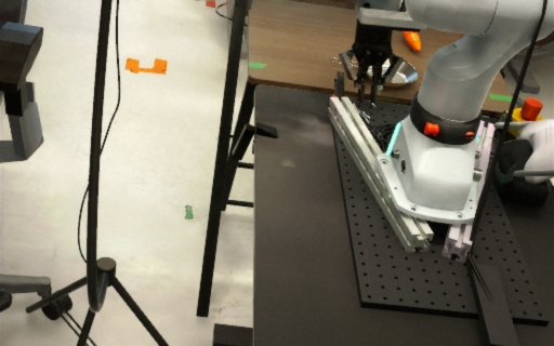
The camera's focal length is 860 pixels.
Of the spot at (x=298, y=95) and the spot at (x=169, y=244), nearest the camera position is the spot at (x=298, y=95).
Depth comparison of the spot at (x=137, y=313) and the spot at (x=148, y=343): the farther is the spot at (x=148, y=343).
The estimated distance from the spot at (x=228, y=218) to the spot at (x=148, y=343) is 0.57 metres.
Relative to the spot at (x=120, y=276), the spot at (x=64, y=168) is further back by 0.35 metres.
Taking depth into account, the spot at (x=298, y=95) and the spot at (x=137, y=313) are 0.57 metres apart.
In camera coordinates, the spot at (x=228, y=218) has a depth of 2.58 metres.
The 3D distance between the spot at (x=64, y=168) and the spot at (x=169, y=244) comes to 0.46 metres.
